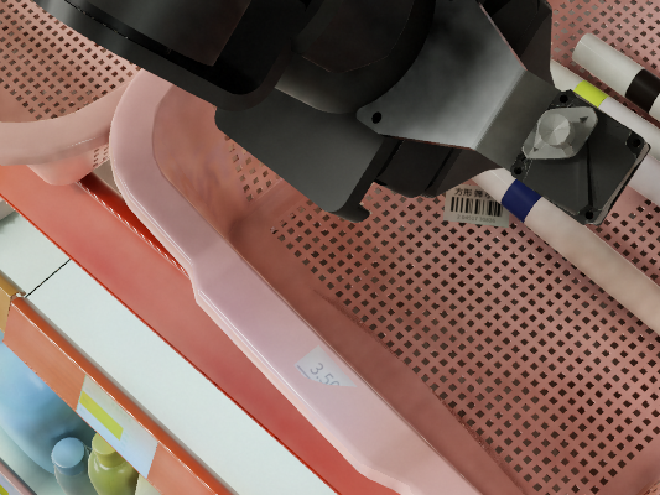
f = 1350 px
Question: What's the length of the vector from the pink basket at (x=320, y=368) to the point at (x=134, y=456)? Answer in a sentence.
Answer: Measured point to point, the pink basket at (x=320, y=368) and the point at (x=134, y=456) are 54.4 centimeters apart.

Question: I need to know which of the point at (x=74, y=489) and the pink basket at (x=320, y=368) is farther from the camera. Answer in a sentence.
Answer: Comparing the point at (x=74, y=489) with the pink basket at (x=320, y=368), the object at greater depth is the point at (x=74, y=489).

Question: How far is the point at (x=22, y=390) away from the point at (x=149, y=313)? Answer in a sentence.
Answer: A string stretched from the point at (x=22, y=390) to the point at (x=149, y=313) would measure 79.7 centimeters.

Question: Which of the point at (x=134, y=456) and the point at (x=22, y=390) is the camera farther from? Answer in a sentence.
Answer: Between the point at (x=22, y=390) and the point at (x=134, y=456), the one that lies farther from the camera is the point at (x=22, y=390).

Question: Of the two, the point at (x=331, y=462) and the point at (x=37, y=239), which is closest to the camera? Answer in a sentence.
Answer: Looking at the point at (x=331, y=462) and the point at (x=37, y=239), what sits nearer the lens is the point at (x=331, y=462).

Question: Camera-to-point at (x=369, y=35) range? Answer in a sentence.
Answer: In camera coordinates, the point at (x=369, y=35) has a depth of 35.4 centimeters.

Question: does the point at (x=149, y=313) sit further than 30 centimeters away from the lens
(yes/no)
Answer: yes

